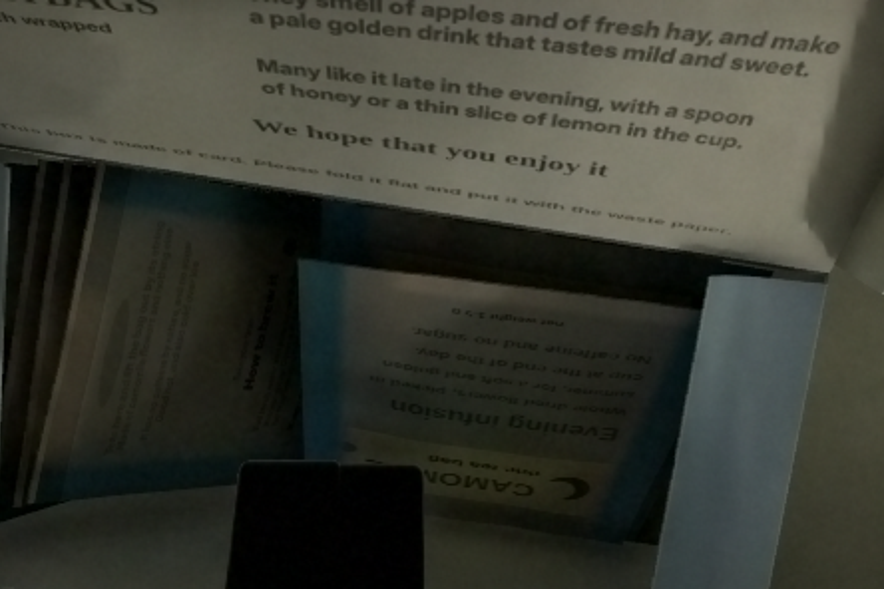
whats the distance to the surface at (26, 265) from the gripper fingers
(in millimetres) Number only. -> 124
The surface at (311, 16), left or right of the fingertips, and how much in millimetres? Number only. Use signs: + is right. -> -5
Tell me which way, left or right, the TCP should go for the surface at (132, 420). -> left
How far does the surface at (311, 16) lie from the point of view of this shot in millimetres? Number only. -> 149
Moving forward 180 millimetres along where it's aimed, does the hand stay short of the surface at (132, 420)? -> Nope
